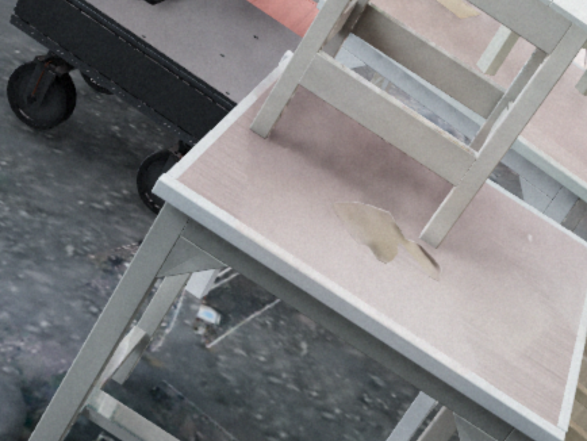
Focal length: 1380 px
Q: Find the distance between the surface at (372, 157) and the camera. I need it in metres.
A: 2.05
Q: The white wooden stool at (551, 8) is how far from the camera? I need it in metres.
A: 1.74
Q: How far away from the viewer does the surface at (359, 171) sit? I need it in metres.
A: 1.99
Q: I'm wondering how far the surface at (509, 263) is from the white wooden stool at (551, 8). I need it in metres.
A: 0.41
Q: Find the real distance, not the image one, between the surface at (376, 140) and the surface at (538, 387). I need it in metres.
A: 0.53
